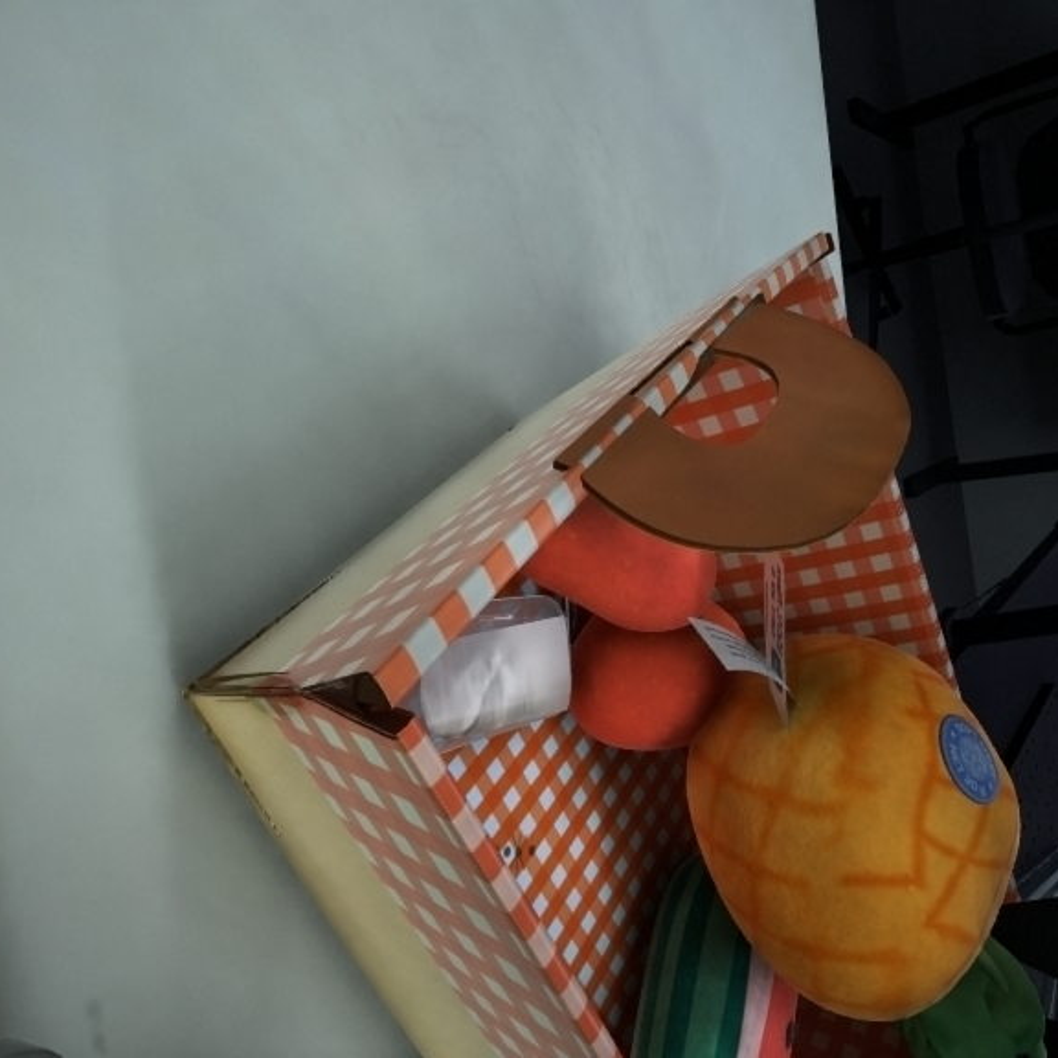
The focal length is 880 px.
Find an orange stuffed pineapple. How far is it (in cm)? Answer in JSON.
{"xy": [884, 796], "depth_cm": 21.1}
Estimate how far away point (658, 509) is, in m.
0.13
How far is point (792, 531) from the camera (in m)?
0.13
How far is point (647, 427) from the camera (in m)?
0.14
